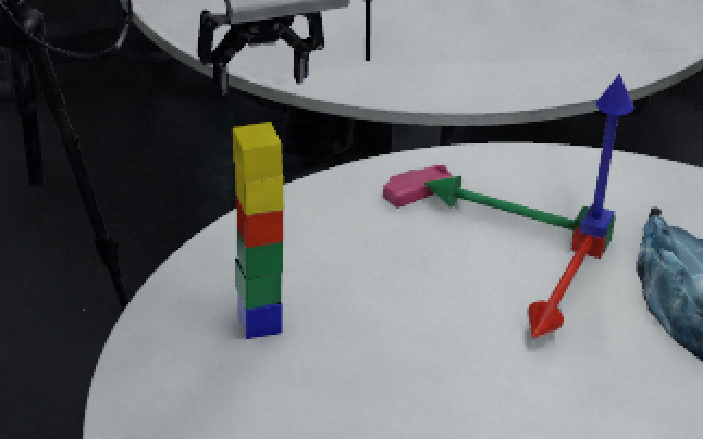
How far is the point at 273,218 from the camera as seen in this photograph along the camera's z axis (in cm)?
186.6

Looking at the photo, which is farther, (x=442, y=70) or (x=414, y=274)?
(x=442, y=70)

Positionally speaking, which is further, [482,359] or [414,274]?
[414,274]

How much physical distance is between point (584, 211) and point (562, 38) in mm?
572

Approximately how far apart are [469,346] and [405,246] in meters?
0.223

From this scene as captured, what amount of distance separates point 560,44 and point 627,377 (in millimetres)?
836

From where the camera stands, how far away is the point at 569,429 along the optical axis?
6.099 feet

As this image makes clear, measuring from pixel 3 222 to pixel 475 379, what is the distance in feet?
5.723

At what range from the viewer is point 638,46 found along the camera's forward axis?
102.73 inches

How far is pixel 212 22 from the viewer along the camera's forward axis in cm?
169.2

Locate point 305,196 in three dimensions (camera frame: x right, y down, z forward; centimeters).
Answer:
(-6.8, -3.4, 223.3)

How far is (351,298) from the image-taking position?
6.710 ft

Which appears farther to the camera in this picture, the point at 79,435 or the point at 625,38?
the point at 79,435

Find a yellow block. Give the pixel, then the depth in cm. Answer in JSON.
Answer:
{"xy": [251, 194], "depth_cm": 183.5}

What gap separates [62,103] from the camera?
2.297 m

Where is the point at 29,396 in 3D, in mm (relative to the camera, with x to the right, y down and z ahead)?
(-631, 349, 2923)

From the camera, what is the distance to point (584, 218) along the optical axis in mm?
2122

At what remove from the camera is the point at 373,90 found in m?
2.471
